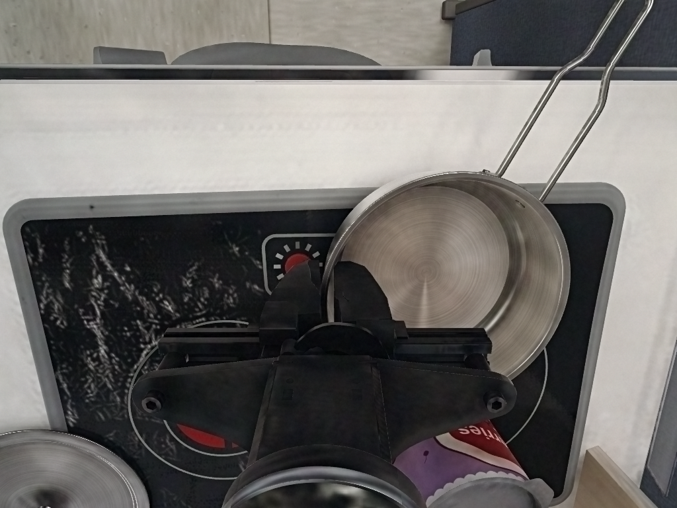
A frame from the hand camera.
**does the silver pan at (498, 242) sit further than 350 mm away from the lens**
No

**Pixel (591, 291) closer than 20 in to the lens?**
Yes

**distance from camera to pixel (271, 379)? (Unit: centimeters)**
The depth is 11.7 cm.

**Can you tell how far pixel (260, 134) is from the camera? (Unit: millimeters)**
Roughly 197 mm.

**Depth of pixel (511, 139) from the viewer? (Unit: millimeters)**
It's about 213 mm away.

